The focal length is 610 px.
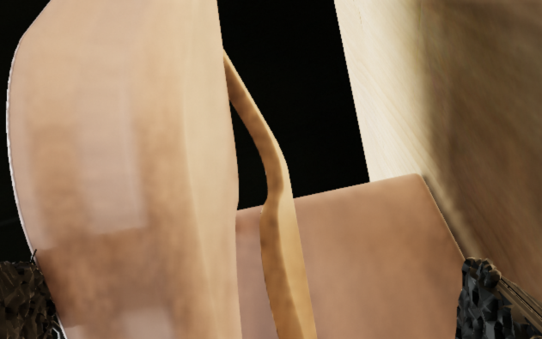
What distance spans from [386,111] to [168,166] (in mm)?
335

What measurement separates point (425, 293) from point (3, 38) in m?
1.475

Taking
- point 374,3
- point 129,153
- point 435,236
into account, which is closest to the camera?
point 129,153

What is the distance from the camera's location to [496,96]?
182mm

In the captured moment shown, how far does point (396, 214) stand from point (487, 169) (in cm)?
9.9

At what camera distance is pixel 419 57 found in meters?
0.274

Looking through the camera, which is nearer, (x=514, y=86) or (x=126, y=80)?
(x=126, y=80)

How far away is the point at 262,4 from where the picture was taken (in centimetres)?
154.3

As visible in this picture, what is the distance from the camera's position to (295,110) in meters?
1.637

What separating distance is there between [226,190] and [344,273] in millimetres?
83

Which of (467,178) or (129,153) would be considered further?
(467,178)

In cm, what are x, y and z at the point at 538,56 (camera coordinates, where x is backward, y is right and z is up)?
(-14.4, 6.3, 2.7)

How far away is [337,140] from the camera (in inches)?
67.81

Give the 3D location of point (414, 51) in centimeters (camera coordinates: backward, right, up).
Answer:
(-28.2, 6.6, 5.4)

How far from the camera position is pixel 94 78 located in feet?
0.316

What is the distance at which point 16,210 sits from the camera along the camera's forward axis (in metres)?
1.624

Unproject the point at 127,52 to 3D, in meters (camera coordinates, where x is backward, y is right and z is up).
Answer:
(-0.100, -0.023, 0.019)

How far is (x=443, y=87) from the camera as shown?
0.796 feet

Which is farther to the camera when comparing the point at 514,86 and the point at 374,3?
the point at 374,3

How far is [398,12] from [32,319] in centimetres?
24.6

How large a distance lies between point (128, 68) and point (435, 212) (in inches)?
9.06

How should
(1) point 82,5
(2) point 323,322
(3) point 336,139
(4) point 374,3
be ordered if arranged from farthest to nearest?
1. (3) point 336,139
2. (4) point 374,3
3. (2) point 323,322
4. (1) point 82,5

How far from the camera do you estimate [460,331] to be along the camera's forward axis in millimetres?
99
